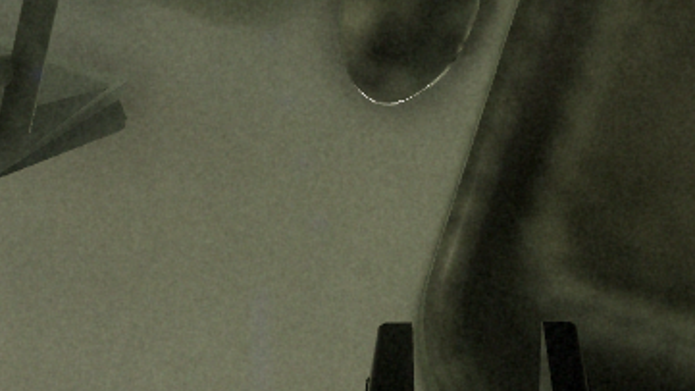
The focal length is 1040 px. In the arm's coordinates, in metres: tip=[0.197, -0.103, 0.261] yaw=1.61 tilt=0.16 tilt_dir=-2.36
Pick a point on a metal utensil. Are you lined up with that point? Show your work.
Metal utensil: at (382, 31)
Spot straight below the gripper: (530, 179)
Gap right in the picture ≈ -0.034 m
Gap up in the picture ≈ 0.064 m
Picture right, in the arm's axes = (cos(yaw), sin(yaw)) = (cos(1.61), sin(1.61)) = (-0.039, 0.999)
Picture up, in the arm's axes = (-sin(yaw), cos(yaw)) = (-0.999, -0.039)
Move = gap right × picture right + gap up × picture up = -0.034 × (-0.039, 0.999) + 0.064 × (-0.999, -0.039) = (-0.063, -0.036) m
Goal = tip + move = (0.197, -0.103) + (-0.063, -0.036) = (0.134, -0.139) m
Length of the move = √((-0.063)² + (-0.036)²) = 0.073 m
Lined up (within 0.02 m)? 0.073 ≥ 0.02, so no
